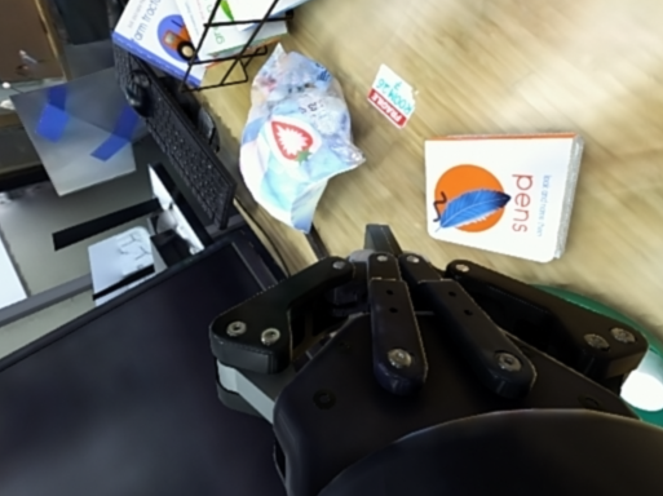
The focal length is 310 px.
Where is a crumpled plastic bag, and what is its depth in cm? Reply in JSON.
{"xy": [287, 146], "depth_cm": 29.2}
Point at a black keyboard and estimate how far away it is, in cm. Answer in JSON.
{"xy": [219, 199], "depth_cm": 52.7}
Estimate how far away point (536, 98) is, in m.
0.217
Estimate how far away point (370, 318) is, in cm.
9.5
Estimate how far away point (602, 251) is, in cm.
22.3
